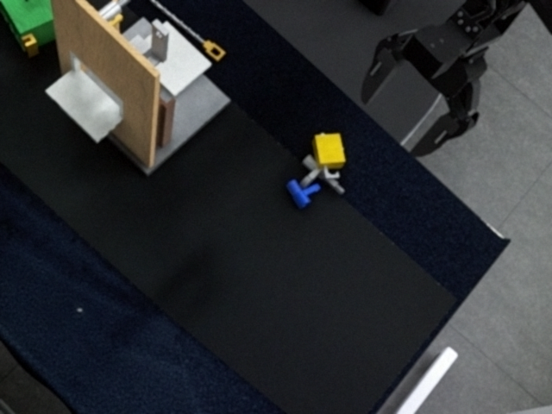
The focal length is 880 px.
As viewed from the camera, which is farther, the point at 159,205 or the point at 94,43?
the point at 159,205

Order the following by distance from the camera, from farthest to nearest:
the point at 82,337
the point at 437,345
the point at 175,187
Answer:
1. the point at 437,345
2. the point at 175,187
3. the point at 82,337

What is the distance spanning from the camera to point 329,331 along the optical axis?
1.21 meters

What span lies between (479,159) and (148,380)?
4.052 feet

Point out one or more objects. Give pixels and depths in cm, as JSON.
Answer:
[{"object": "crank", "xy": [320, 172], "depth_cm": 126.1}, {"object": "chain", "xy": [208, 46], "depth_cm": 130.4}, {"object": "weight", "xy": [327, 147], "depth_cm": 125.2}, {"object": "pawl", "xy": [299, 197], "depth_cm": 124.3}]

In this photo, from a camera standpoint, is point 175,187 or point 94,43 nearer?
point 94,43

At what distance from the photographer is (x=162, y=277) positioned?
3.921ft

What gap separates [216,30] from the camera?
132.3cm

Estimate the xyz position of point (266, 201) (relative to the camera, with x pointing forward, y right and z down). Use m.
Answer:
(1.252, -0.014, -0.008)

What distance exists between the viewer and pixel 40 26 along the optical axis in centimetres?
122.1

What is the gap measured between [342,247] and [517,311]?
3.057 feet

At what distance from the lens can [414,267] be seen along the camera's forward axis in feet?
4.12

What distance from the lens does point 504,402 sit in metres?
1.97

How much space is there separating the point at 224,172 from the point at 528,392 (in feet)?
3.54

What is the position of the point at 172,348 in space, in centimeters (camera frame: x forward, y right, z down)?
(117.1, -13.9, 18.9)

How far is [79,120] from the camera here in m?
1.14

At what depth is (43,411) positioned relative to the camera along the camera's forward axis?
180.5cm

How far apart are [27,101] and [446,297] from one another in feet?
2.15
